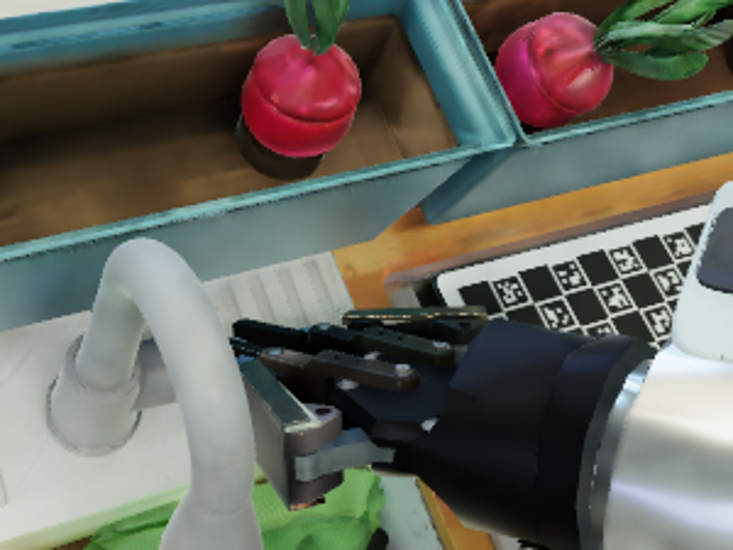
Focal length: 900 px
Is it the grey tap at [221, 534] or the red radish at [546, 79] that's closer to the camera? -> That's the grey tap.
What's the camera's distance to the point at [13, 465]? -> Estimated at 423 mm.
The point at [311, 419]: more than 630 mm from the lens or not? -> No.
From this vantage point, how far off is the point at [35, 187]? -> Maybe 374 mm.
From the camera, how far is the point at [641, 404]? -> Around 258 mm.
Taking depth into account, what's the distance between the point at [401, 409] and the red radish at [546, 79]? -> About 189 mm, straight-line.
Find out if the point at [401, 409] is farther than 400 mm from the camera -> No.
